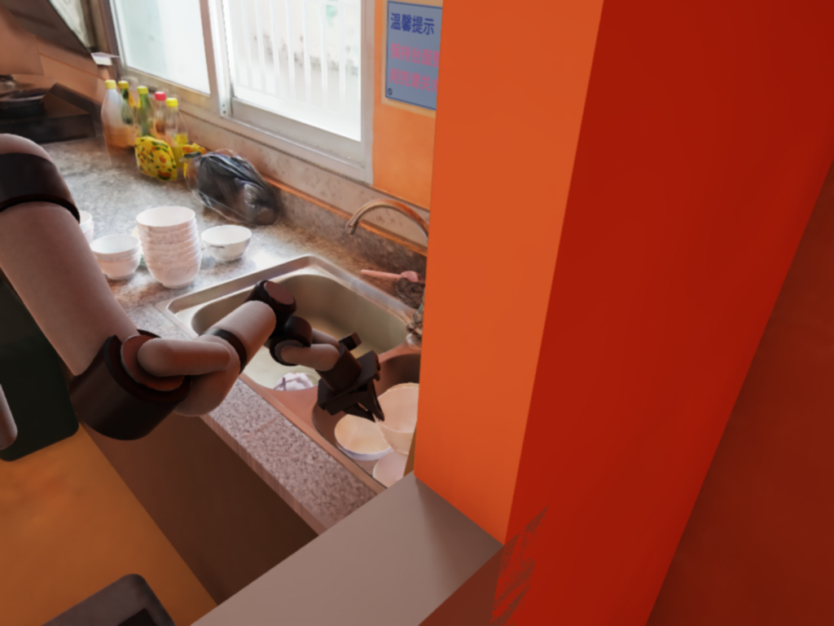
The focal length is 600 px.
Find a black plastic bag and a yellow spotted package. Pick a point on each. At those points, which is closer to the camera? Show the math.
Black plastic bag: pixel (248, 198), depth ≈ 164.6 cm
Yellow spotted package: pixel (158, 167), depth ≈ 192.8 cm
Comparison: 164.6 < 192.8
Answer: black plastic bag
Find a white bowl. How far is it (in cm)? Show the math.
Pixel: (228, 252)
Edges: (203, 244), (249, 244)
Apparent size = 249 - 203 = 46 px
Physical size ≈ 10.4 cm
Distance from the camera = focal length × physical size / apparent size = 600 × 10.4 / 46 = 135.7 cm
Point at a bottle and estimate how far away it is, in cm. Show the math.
Pixel: (126, 133)
Edges: (109, 80), (127, 168)
Apparent size = √((127 - 109)² + (168 - 80)²) = 90 px
Physical size ≈ 28.1 cm
Distance from the camera = focal length × physical size / apparent size = 600 × 28.1 / 90 = 187.3 cm
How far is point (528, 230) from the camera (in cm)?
35.0
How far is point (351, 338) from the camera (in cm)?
95.8
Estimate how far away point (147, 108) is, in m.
2.031
